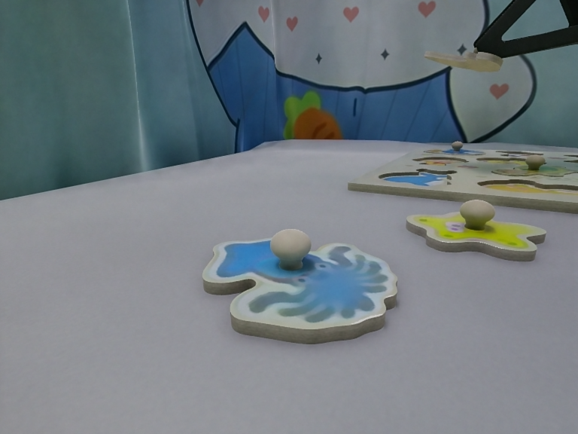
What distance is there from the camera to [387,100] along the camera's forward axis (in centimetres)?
51.4

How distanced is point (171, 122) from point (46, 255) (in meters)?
0.283

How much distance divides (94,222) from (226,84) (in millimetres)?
368

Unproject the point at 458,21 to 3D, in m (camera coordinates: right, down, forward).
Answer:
(0.236, -0.272, 0.452)

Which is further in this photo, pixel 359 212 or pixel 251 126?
pixel 251 126

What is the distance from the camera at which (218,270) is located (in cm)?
9.9

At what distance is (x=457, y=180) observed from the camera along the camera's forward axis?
0.226 metres

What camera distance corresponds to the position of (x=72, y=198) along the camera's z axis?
210 millimetres

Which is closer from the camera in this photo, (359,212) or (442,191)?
(359,212)

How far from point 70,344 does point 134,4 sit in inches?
14.50

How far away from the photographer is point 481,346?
72mm

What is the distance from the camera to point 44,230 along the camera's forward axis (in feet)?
0.491

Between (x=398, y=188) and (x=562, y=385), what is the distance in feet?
0.513

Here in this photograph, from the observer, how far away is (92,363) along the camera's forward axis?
0.223 ft

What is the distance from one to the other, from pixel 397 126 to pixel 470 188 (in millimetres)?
364

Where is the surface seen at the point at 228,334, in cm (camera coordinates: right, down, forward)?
(-1.4, 2.8, 7.7)

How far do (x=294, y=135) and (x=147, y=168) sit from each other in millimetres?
315

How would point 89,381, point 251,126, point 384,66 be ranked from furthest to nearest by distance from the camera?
point 251,126
point 384,66
point 89,381

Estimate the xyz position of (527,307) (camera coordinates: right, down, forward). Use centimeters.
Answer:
(6.4, 2.4, 8.6)

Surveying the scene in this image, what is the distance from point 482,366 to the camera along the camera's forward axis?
0.066 metres

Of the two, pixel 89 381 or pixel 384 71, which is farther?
pixel 384 71

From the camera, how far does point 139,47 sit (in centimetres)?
33.8

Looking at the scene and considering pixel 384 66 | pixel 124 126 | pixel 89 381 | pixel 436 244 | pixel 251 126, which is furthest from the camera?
pixel 251 126
